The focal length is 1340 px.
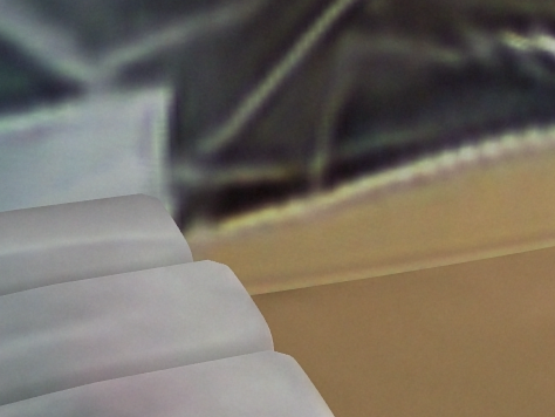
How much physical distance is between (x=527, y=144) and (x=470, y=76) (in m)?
0.031

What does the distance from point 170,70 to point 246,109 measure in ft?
0.077

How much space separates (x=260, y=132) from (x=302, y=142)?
1.3 centimetres

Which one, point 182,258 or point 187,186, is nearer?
point 182,258

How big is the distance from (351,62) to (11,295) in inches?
4.39

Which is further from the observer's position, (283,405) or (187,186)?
(187,186)

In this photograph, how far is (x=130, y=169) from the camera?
0.352 m

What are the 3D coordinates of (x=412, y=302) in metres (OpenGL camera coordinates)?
(0.038, -0.026, -0.376)

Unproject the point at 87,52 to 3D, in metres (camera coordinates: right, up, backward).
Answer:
(-0.047, 0.039, -0.336)

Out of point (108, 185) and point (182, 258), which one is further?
point (108, 185)

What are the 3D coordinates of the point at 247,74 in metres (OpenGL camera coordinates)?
(-0.008, 0.035, -0.350)

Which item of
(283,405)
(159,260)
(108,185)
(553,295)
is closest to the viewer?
(283,405)

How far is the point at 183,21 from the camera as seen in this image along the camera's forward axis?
33.9 cm

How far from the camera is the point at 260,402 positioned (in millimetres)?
268

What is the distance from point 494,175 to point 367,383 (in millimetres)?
83

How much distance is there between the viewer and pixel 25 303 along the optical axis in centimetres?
30.3

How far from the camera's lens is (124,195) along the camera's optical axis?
0.355 metres

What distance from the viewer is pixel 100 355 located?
28.5cm

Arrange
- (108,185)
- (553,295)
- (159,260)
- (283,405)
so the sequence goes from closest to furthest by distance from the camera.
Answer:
1. (283,405)
2. (159,260)
3. (108,185)
4. (553,295)

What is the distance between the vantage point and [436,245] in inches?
15.40

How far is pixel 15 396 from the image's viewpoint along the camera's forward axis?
0.915 feet

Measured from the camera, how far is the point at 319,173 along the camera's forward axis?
1.210ft

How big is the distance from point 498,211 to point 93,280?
0.136 m
